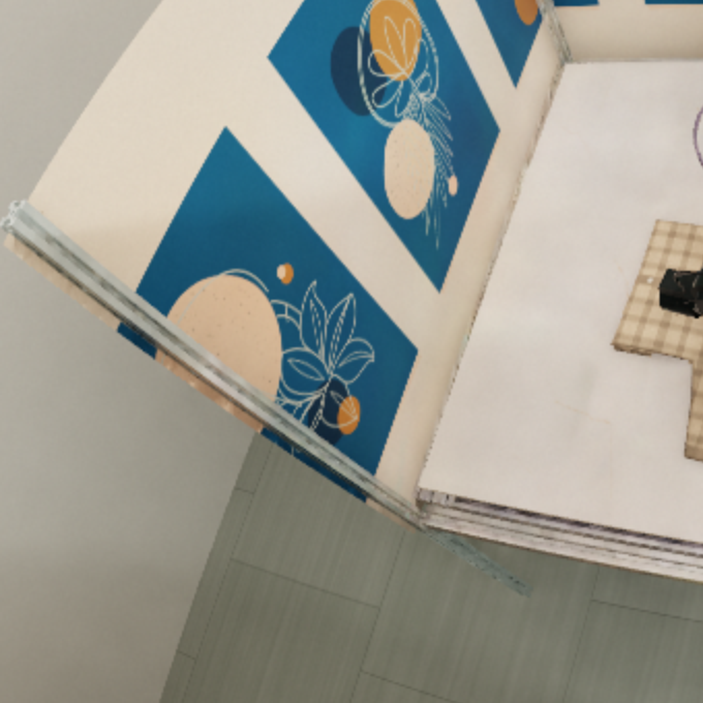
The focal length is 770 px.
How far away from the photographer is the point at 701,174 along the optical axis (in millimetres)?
1439

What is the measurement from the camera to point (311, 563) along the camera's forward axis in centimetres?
235.6

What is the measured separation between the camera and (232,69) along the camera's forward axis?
945 mm

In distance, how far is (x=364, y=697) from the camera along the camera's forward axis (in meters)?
2.060

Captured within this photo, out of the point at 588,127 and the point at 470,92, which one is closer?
the point at 470,92

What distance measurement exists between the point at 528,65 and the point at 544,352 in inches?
28.05

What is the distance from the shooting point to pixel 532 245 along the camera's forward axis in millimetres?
1561

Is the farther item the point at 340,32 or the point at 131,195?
the point at 340,32

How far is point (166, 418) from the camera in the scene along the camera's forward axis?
2371 millimetres

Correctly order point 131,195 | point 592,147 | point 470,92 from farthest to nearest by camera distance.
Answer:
point 592,147
point 470,92
point 131,195

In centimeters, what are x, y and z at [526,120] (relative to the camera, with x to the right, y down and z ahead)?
(39.1, -53.5, 169.2)

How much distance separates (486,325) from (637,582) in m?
0.862

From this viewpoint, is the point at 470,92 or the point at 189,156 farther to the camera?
the point at 470,92

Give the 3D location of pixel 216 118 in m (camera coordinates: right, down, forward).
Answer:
(-0.177, -0.289, 0.936)

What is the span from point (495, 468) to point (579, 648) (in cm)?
79.7

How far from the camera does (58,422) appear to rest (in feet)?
6.691

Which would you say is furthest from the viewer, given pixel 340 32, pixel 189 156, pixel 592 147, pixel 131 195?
pixel 592 147

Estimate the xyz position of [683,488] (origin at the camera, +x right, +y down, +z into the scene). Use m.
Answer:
(0.543, 0.230, 1.174)

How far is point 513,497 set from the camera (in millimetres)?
1321

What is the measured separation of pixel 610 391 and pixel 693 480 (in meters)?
0.230

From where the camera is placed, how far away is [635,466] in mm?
1235

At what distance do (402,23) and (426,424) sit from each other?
2.420ft

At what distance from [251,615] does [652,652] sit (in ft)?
4.116
